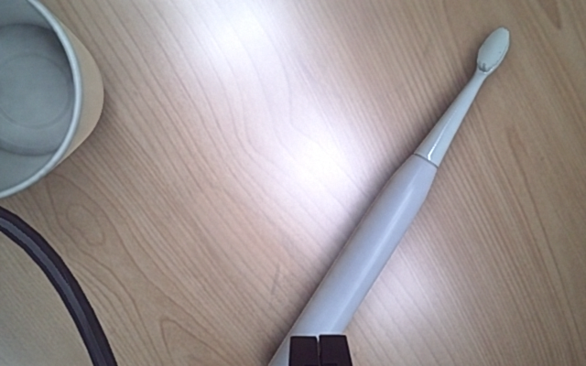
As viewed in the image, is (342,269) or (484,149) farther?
(484,149)

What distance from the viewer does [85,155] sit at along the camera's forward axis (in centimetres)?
28.0

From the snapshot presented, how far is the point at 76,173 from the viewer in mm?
280

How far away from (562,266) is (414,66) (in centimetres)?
15.7

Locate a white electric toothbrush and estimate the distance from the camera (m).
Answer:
(353,275), 0.293 m

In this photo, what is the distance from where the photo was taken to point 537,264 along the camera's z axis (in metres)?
0.341

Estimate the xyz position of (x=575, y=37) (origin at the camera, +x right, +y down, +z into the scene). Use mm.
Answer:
(161, -83, 321)

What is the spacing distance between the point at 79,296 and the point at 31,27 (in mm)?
219

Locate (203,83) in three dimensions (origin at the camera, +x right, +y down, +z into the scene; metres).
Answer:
(-0.045, -0.050, 0.285)

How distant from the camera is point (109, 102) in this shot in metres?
0.278

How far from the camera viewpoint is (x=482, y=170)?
0.323 m

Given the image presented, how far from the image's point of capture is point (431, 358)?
0.337 metres

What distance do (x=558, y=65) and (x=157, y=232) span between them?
24.3 cm

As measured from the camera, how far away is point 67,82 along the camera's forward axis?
10.62 inches

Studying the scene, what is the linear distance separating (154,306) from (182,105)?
0.107 metres

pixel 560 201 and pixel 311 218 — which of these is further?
pixel 560 201

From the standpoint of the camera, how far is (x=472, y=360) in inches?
13.50
